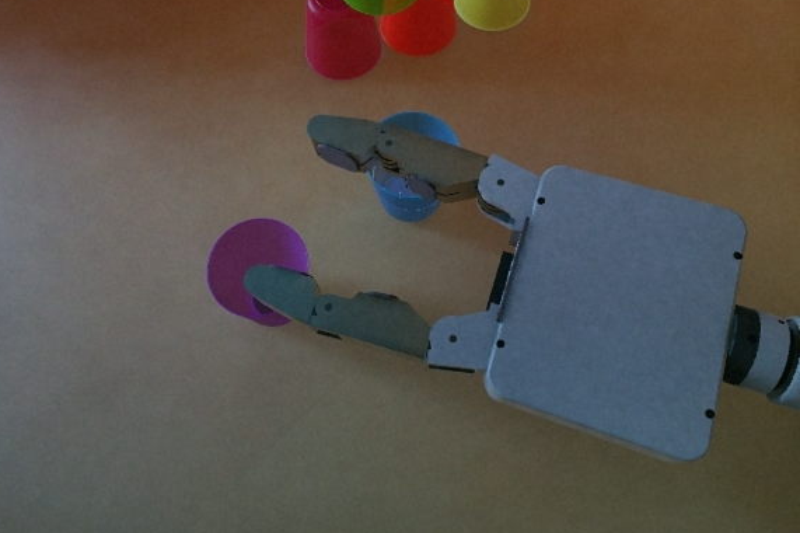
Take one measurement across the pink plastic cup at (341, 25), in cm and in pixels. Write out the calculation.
Actual size: about 6.7 cm
Endpoints: (306, 25), (376, 25)
Apparent size = 376 - 306 = 70 px
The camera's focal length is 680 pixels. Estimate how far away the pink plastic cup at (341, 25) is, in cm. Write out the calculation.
Distance = focal length * actual size / apparent size = 680 * 6.7 / 70 = 65.1 cm
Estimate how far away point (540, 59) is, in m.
0.677
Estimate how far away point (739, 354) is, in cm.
39.0
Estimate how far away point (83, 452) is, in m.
0.550
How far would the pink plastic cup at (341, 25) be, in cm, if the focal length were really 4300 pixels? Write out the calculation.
Distance = focal length * actual size / apparent size = 4300 * 6.7 / 70 = 411.6 cm
